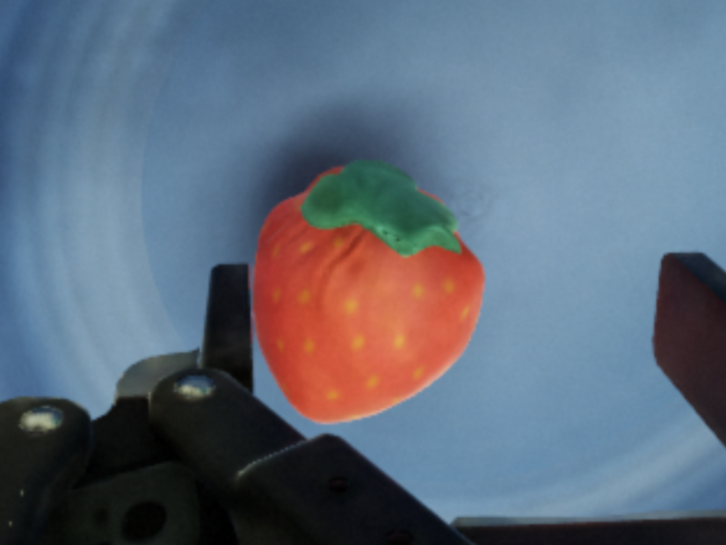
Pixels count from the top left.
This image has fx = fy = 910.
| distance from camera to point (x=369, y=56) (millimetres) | 212 |
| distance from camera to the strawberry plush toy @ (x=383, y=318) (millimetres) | 186 |
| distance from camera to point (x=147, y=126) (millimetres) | 212 |
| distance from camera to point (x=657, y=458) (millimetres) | 271 |
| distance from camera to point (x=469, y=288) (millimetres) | 191 |
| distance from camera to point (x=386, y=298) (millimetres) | 185 |
